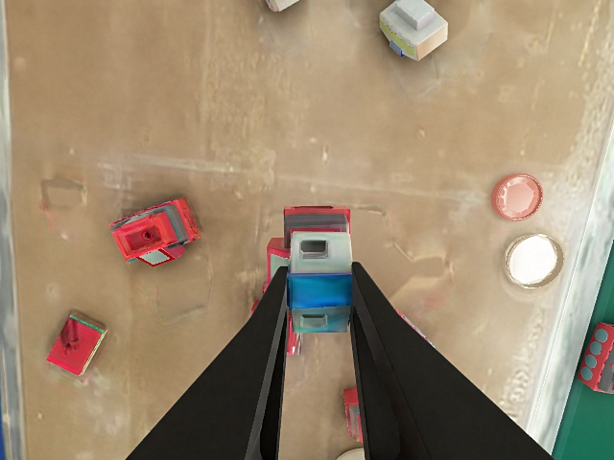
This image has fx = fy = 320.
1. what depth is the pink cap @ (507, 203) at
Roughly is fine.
~22 centimetres
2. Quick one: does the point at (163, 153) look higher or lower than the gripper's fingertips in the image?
higher
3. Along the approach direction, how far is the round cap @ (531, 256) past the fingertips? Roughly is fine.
~8 centimetres
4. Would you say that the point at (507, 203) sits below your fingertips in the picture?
no
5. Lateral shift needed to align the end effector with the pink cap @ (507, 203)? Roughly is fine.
right by 13 centimetres
